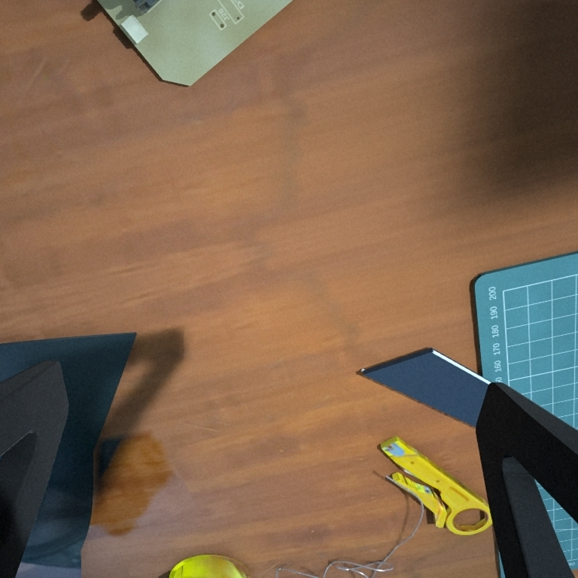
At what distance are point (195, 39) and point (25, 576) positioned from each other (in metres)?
0.274

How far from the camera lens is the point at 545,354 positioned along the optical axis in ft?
0.827

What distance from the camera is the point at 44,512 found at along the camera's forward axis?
27.1 centimetres

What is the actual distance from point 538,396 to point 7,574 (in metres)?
0.236

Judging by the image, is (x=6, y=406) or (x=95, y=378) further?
(x=95, y=378)

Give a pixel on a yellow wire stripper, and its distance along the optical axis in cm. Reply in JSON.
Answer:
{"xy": [406, 458], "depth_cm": 28.1}

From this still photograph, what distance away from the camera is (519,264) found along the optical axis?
0.230 metres

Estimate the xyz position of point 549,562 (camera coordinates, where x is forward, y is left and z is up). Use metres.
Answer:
(0.099, -0.046, -0.048)

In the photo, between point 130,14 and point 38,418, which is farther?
point 130,14

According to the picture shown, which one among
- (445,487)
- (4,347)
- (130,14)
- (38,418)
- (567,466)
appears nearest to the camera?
(567,466)

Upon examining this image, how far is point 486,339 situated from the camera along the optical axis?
24.6cm

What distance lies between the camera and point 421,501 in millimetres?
290

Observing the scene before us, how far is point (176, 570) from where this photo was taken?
1.070 feet

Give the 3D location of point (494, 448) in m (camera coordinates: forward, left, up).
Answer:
(0.113, -0.041, -0.032)

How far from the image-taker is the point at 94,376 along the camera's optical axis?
0.816 ft

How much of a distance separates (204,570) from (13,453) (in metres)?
0.245

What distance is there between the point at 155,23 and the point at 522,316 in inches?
7.23

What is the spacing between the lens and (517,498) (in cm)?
10.5
